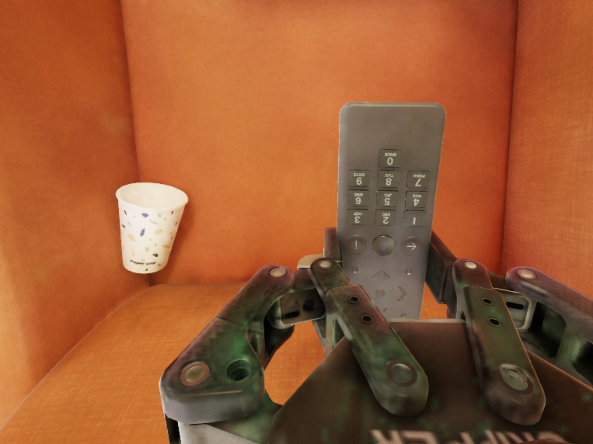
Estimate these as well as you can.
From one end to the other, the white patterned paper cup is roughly 128 millimetres.
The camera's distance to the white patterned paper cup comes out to 404 millimetres.
